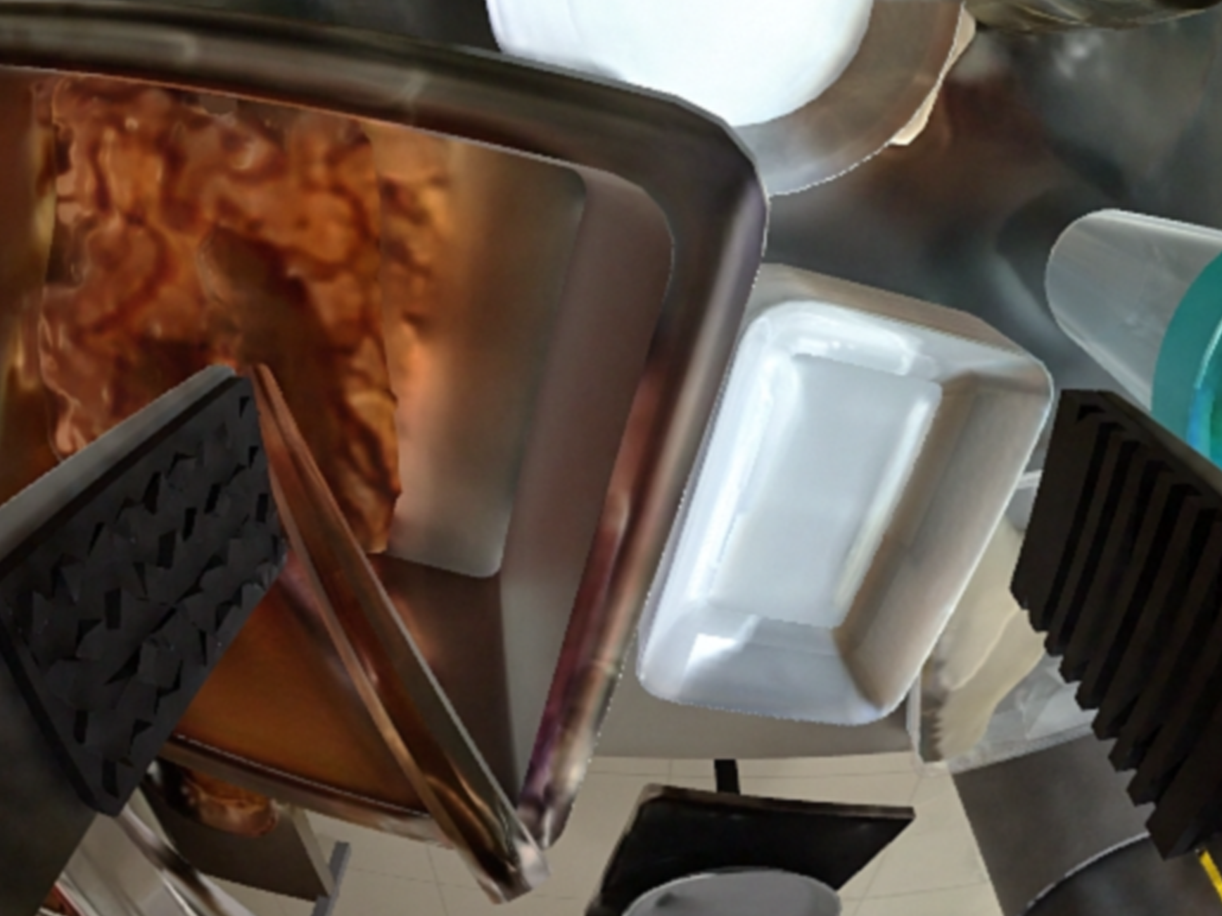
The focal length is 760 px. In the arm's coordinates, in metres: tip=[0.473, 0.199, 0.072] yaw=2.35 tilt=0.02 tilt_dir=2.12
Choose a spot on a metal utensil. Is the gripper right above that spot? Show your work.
Metal utensil: pixel (404, 710)
Spot straight below the gripper: (652, 240)
Gap right in the picture ≈ -0.080 m
Gap up in the picture ≈ -0.154 m
Picture right, in the arm's axes = (cos(yaw), sin(yaw)) = (cos(2.35), sin(2.35)) = (-0.703, 0.711)
Picture up, in the arm's axes = (-sin(yaw), cos(yaw)) = (-0.711, -0.703)
Move = gap right × picture right + gap up × picture up = -0.080 × (-0.703, 0.711) + (-0.154) × (-0.711, -0.703) = (0.166, 0.051) m
New position = tip + move = (0.473, 0.199) + (0.166, 0.051) = (0.639, 0.250) m
Length of the move = √(0.166² + 0.051²) = 0.174 m
Lined up (within 0.02 m)? 0.174 ≥ 0.02, so no
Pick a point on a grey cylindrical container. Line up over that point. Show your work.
Grey cylindrical container: pixel (1004, 1)
Spot straight below the gripper: (652, 240)
Gap right in the picture ≈ 0.125 m
Gap up in the picture ≈ 0.083 m
Picture right, in the arm's axes = (cos(yaw), sin(yaw)) = (cos(2.35), sin(2.35)) = (-0.703, 0.711)
Picture up, in the arm's axes = (-sin(yaw), cos(yaw)) = (-0.711, -0.703)
Move = gap right × picture right + gap up × picture up = 0.125 × (-0.703, 0.711) + 0.083 × (-0.711, -0.703) = (-0.147, 0.031) m
New position = tip + move = (0.473, 0.199) + (-0.147, 0.031) = (0.326, 0.230) m
Length of the move = √((-0.147)² + 0.031²) = 0.150 m
Already lined up (within 0.02 m)? 0.150 ≥ 0.02, so no
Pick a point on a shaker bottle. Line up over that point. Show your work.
Shaker bottle: pixel (1216, 300)
Spot straight below the gripper: (652, 240)
Gap right in the picture ≈ 0.174 m
Gap up in the picture ≈ -0.005 m
Picture right, in the arm's axes = (cos(yaw), sin(yaw)) = (cos(2.35), sin(2.35)) = (-0.703, 0.711)
Picture up, in the arm's axes = (-sin(yaw), cos(yaw)) = (-0.711, -0.703)
Move = gap right × picture right + gap up × picture up = 0.174 × (-0.703, 0.711) + (-0.005) × (-0.711, -0.703) = (-0.119, 0.127) m
New position = tip + move = (0.473, 0.199) + (-0.119, 0.127) = (0.354, 0.326) m
Length of the move = √((-0.119)² + 0.127²) = 0.174 m
Already lined up (within 0.02 m)? 0.174 ≥ 0.02, so no
